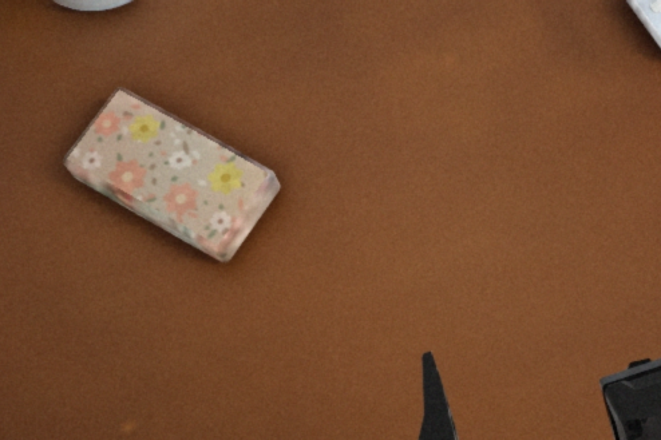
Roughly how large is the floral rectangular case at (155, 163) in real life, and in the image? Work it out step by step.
Real size ≈ 10.9 cm
Endpoints: (88, 125), (256, 222)
Size in the image = sqrt((256 - 88)^2 + (222 - 125)^2) = 194 px
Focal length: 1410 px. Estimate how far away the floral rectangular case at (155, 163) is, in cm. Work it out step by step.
Distance = focal length * real size / size in the image = 1410 * 10.9 / 194 = 79.2 cm
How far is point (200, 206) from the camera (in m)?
0.748
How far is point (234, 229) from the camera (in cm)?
74.3
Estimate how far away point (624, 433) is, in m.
0.345
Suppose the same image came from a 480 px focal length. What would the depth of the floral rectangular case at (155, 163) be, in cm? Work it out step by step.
Distance = focal length * real size / size in the image = 480 * 10.9 / 194 = 27.0 cm
